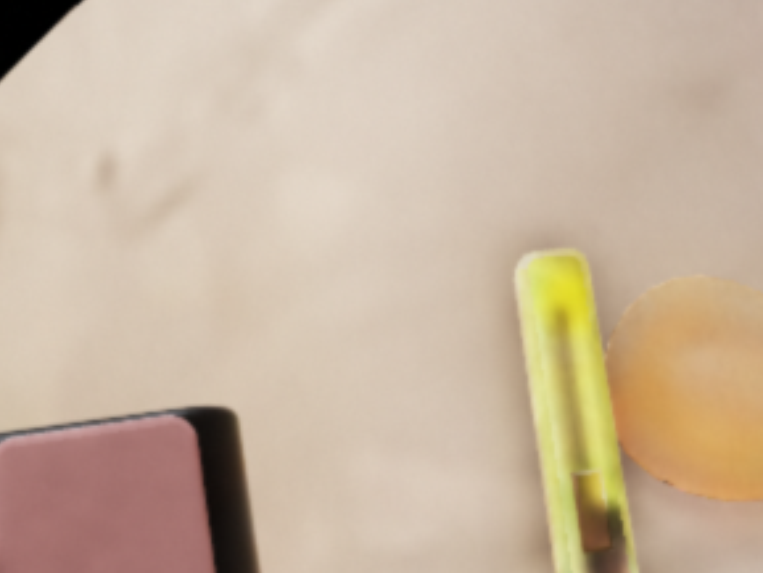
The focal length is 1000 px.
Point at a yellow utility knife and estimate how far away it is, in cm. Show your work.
Pixel: (566, 423)
Opposite edges: (544, 493), (622, 482)
Span in pixels = √((622 - 544)² + (493 - 482)²) = 79 px
Actual span ≈ 1.5 cm
Depth = focal length × actual span / span in pixels = 1000 × 1.5 / 79 = 19.0 cm
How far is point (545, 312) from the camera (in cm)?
20.3
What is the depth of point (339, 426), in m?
0.206
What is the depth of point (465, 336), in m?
0.211
